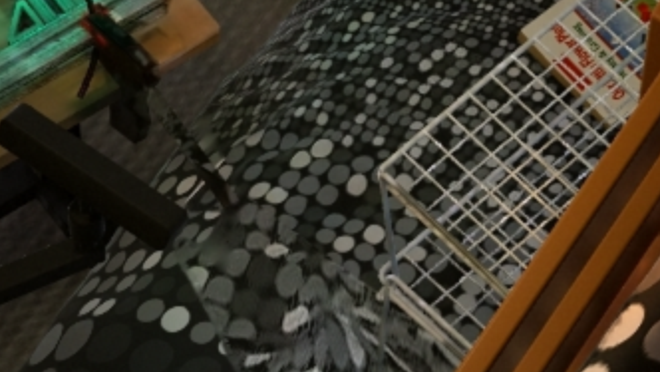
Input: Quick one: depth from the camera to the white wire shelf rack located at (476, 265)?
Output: roughly 396 centimetres
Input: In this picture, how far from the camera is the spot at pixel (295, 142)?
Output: roughly 447 centimetres
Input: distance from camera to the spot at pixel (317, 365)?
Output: roughly 430 centimetres
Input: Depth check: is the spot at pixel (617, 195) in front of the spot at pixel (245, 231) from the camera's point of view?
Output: yes
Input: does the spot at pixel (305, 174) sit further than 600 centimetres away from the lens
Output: no
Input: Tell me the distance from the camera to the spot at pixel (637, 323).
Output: roughly 334 centimetres
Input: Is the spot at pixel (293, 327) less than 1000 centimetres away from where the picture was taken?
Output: yes
